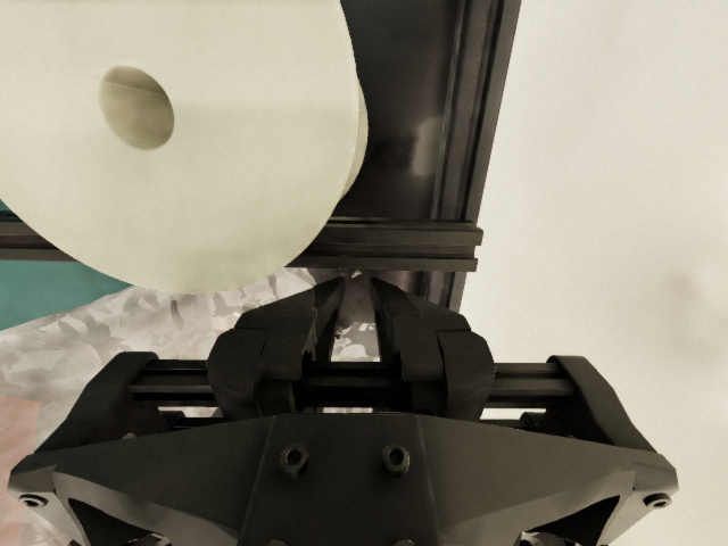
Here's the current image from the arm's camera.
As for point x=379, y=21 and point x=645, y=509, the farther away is point x=379, y=21.
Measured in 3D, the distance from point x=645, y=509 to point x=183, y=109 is 0.145 m.
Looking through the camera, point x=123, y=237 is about 0.080 m away.
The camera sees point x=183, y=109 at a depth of 0.066 m.
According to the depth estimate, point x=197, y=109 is 0.066 m from the camera.
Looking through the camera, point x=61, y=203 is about 0.077 m away.
